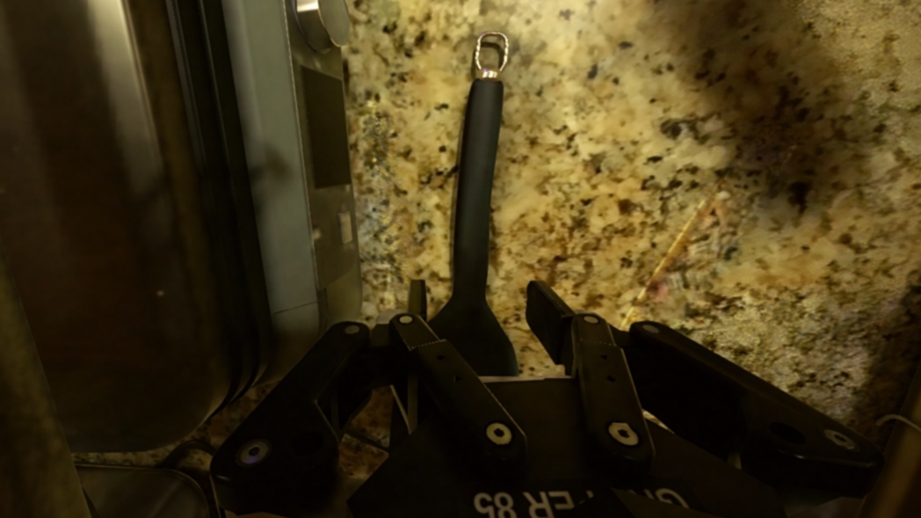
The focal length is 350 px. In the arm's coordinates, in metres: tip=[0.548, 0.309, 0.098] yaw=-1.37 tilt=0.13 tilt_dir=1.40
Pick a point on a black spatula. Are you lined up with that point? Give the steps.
Black spatula: at (481, 114)
Going straight down, the gripper lands at: (470, 256)
Error right in the picture: about 0.002 m
Error up in the picture: about 0.091 m
Picture right, in the arm's axes = (cos(yaw), sin(yaw)) = (cos(-1.37), sin(-1.37)) = (0.199, -0.980)
Picture up, in the arm's axes = (-sin(yaw), cos(yaw)) = (0.980, 0.199)
Move = error right * picture right + error up * picture up = 0.002 * (0.199, -0.980) + 0.091 * (0.980, 0.199) = (0.090, 0.016) m
Goal = tip + move = (0.548, 0.309) + (0.090, 0.016) = (0.638, 0.325) m
Length of the move = sqrt(0.090^2 + 0.016^2) = 0.091 m
Lined up (within 0.02 m)? 0.091 >= 0.02, so no
